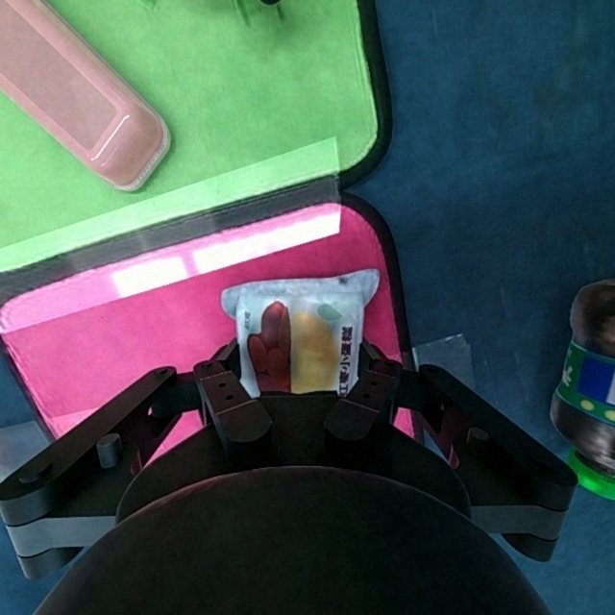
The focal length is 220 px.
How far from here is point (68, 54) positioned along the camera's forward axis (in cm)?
10.2

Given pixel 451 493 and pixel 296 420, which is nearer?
pixel 451 493

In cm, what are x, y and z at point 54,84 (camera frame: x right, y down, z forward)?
(-12.1, -10.7, 10.4)

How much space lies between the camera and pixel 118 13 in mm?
119

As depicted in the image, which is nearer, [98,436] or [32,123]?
[98,436]

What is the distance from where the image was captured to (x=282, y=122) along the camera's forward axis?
0.132 metres

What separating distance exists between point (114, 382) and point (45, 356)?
0.052m

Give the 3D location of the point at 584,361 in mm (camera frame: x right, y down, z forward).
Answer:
(189, 37, 148)

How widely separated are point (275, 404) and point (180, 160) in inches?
6.07

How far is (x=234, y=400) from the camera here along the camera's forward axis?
0.072m

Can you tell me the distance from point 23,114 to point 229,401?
210 mm

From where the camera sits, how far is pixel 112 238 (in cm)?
14.4

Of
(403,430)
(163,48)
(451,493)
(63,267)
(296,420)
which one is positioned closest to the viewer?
(451,493)

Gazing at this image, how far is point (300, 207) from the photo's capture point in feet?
0.469

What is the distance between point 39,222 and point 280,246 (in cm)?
15.6

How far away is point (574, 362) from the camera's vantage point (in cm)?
15.5

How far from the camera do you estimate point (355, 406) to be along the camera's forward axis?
65 millimetres
